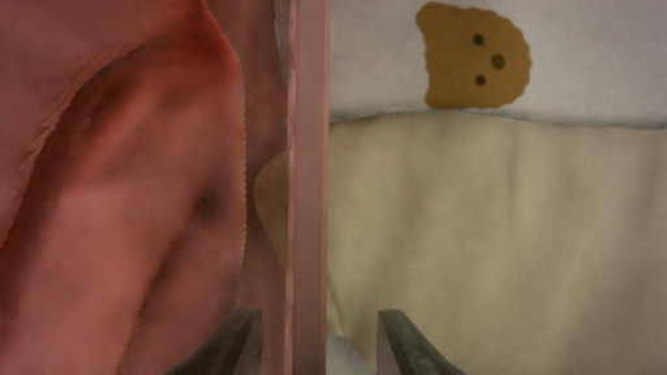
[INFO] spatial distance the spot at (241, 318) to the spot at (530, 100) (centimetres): 10
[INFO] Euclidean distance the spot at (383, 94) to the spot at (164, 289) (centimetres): 8
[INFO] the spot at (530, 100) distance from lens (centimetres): 17
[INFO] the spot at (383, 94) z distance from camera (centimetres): 18
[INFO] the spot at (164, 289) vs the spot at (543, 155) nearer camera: spot at (164, 289)
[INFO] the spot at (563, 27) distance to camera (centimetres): 16
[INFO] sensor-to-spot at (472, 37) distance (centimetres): 17
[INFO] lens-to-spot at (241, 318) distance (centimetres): 13
